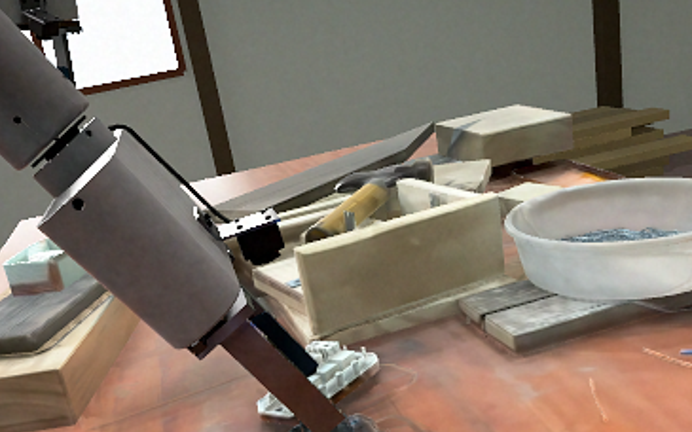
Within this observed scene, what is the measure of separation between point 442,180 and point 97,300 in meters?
0.41

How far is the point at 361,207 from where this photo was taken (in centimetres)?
77.6

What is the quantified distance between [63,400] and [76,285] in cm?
16.7

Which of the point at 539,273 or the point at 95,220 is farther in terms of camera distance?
the point at 539,273

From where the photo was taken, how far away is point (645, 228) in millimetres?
729

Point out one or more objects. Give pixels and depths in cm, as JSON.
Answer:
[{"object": "grey weathered board", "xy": [14, 336], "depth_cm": 60.1}]

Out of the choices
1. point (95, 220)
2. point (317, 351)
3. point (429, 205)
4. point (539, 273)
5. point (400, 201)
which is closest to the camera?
point (95, 220)

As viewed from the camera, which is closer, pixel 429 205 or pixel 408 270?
pixel 408 270

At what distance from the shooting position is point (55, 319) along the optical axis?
0.64 m

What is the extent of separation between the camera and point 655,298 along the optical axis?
0.60 m

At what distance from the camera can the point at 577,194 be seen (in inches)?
29.13

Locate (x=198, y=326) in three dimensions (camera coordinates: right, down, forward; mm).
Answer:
(-69, 52, 352)

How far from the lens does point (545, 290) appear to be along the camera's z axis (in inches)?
25.31

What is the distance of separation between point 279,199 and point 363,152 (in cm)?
22.5

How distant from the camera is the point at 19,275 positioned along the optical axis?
2.293 feet

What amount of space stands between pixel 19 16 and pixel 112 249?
60.7 centimetres

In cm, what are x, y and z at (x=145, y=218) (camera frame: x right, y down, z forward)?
(-8.9, 0.2, 33.8)

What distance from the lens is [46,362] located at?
58.1 cm
